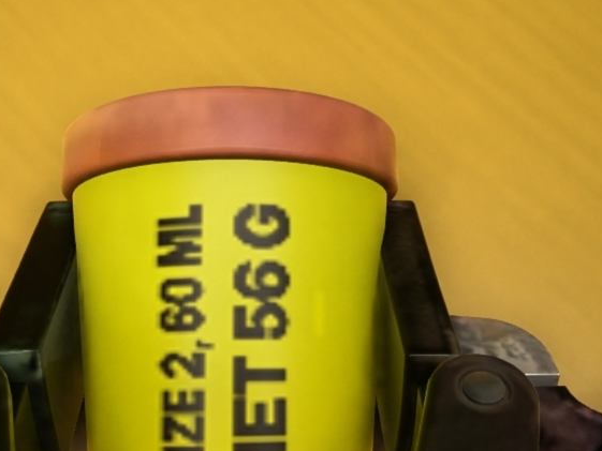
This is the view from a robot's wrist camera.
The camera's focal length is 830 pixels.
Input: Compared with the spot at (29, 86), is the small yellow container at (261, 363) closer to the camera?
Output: yes
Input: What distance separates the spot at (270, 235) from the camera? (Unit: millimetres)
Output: 102 mm
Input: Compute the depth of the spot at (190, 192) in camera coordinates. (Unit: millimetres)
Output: 102 mm
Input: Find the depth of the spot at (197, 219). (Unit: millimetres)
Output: 102 mm
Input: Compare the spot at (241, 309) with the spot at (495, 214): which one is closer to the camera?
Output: the spot at (241, 309)
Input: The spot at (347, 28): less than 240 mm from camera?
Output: yes
